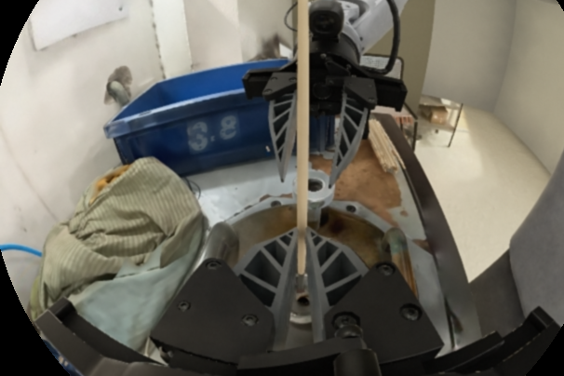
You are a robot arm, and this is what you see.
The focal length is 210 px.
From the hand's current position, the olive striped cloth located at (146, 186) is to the left.
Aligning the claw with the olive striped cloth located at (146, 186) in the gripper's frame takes 23 centimetres to the left and 1 centimetre down.
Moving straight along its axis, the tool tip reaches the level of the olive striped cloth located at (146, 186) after 14 centimetres.
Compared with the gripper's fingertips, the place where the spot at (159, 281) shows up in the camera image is lower.
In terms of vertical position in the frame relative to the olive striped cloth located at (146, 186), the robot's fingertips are further down.
